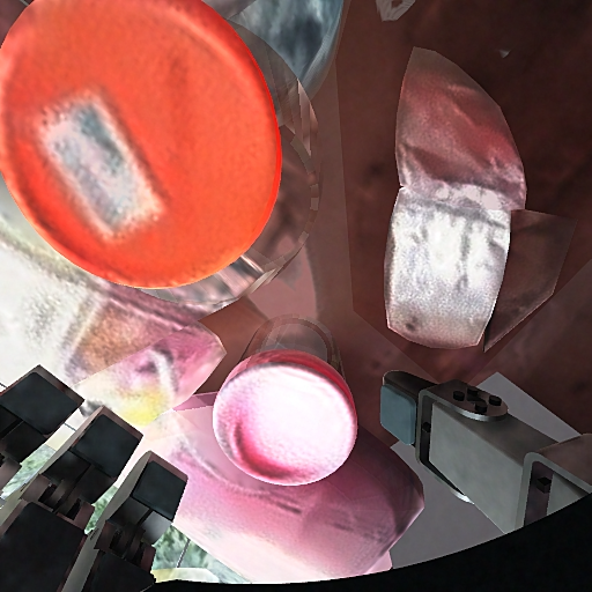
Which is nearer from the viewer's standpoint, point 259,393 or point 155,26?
point 155,26

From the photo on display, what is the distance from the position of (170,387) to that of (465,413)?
17.3 centimetres

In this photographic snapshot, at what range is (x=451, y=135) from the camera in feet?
0.638

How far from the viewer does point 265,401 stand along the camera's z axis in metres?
0.154

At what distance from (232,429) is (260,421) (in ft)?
0.057

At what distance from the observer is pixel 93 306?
5.98 inches

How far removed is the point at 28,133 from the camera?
0.088 metres

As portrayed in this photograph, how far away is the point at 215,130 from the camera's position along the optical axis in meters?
0.087

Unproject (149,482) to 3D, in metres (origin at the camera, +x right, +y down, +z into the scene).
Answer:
(-0.067, 0.085, 0.128)

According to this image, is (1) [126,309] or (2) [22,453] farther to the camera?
(1) [126,309]

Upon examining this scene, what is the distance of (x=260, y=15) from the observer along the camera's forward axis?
13.1cm

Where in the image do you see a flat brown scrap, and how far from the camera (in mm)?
(527, 288), 222 mm

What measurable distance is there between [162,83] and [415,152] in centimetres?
17.3

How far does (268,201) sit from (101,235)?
0.058 m

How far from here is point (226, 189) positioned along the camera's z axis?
0.091 m

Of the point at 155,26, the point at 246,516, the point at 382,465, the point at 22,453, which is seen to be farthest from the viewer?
the point at 382,465

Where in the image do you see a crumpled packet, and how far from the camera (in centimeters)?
[479,183], 20.1 centimeters

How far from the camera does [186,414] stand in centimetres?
19.0

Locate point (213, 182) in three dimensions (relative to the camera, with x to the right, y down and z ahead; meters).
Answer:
(-0.027, -0.037, 0.091)
